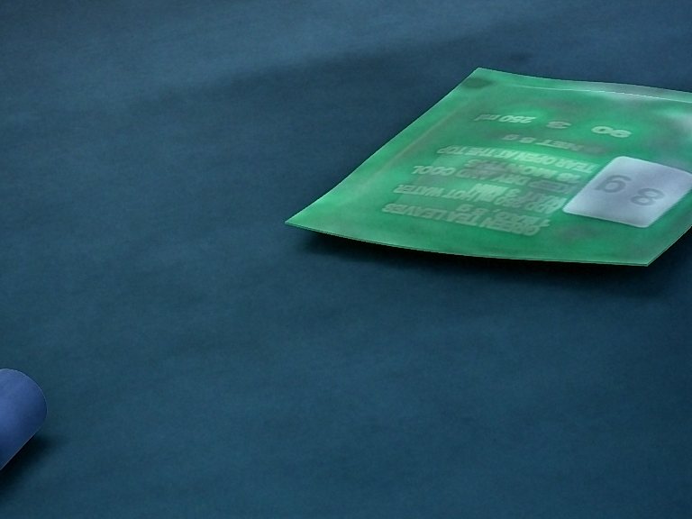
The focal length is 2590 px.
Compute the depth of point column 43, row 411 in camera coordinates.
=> 0.503 m
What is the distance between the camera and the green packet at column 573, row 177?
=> 0.570 m
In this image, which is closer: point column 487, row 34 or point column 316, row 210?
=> point column 316, row 210
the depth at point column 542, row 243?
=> 0.546 m
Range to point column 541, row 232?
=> 0.550 m
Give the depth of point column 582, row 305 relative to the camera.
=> 0.533 m
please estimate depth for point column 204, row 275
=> 0.567 m
